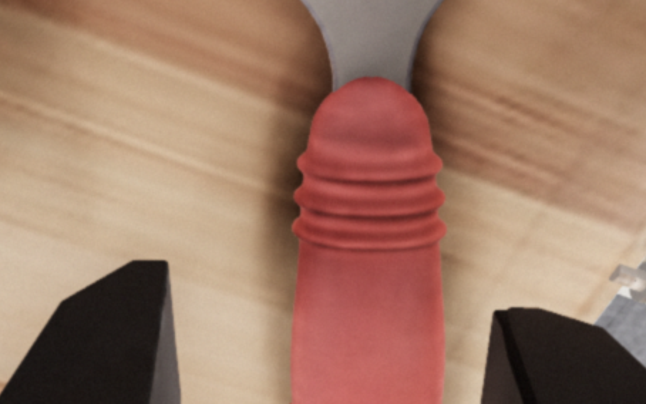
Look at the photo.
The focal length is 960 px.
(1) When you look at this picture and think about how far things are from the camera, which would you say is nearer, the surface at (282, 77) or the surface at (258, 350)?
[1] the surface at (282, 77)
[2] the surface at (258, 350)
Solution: 1
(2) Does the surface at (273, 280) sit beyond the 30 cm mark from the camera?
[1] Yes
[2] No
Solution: 2
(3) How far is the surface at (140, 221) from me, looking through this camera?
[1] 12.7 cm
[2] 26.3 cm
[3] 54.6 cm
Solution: 1
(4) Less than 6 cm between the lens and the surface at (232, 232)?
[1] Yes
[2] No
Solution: 2
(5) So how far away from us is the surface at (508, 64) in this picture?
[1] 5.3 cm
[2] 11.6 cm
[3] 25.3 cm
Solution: 2
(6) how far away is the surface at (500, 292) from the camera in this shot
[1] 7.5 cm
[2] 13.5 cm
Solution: 2
